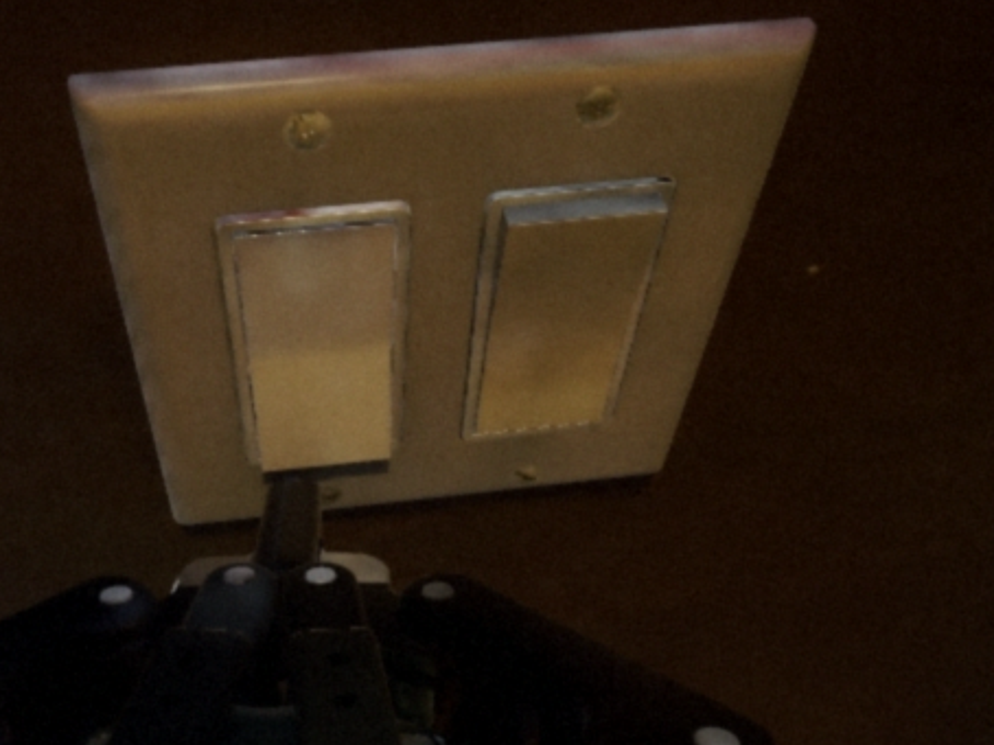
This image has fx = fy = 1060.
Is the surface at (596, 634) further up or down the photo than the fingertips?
down
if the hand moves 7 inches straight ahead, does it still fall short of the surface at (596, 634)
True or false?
false
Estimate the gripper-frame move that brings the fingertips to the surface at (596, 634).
right 3.4 inches; down 3.1 inches; forward 3.5 inches
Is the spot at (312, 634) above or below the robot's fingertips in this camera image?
below
